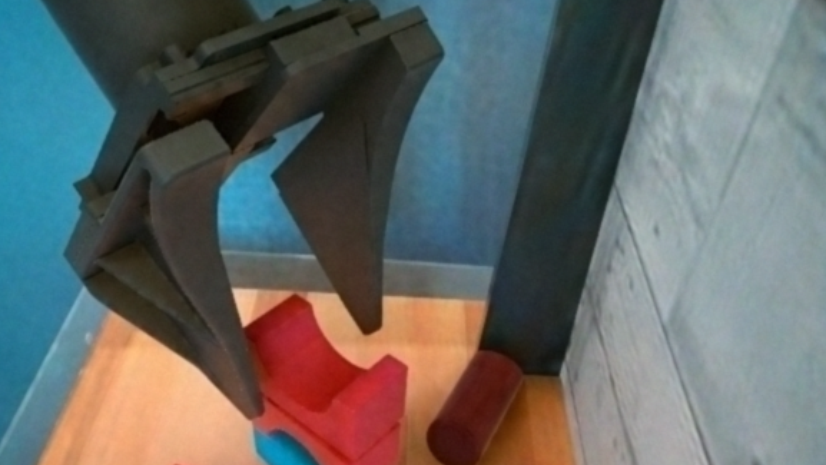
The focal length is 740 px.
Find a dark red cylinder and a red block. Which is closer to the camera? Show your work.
Dark red cylinder: pixel (494, 394), depth ≈ 34.4 cm
Red block: pixel (318, 397), depth ≈ 28.3 cm
Compare the depths: 28.3 < 34.4
Closer to the camera: red block
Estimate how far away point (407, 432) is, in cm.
35.8
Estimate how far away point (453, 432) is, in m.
0.332
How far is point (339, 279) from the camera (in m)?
0.305
